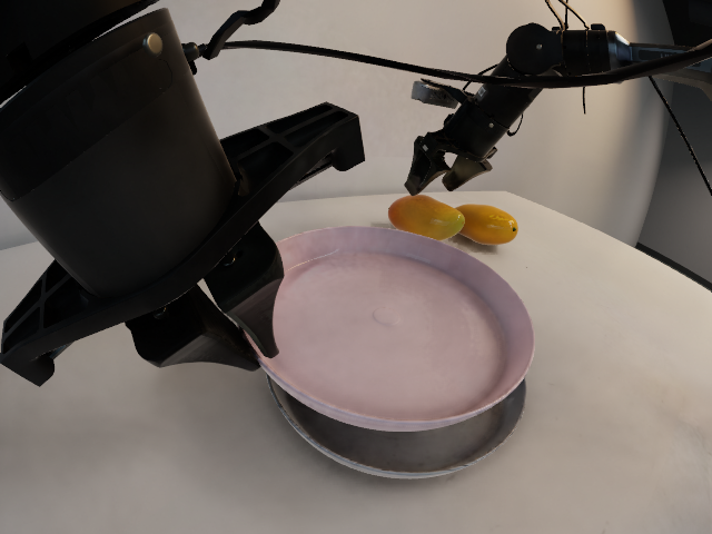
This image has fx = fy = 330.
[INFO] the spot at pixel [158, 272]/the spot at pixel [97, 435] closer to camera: the spot at pixel [158, 272]
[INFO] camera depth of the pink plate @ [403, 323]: 20.2 cm
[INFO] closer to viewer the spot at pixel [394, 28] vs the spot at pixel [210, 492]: the spot at pixel [210, 492]
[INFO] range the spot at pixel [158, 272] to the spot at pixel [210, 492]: 13.8 cm
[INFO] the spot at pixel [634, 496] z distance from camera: 12.2 cm
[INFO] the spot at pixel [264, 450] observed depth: 16.3 cm
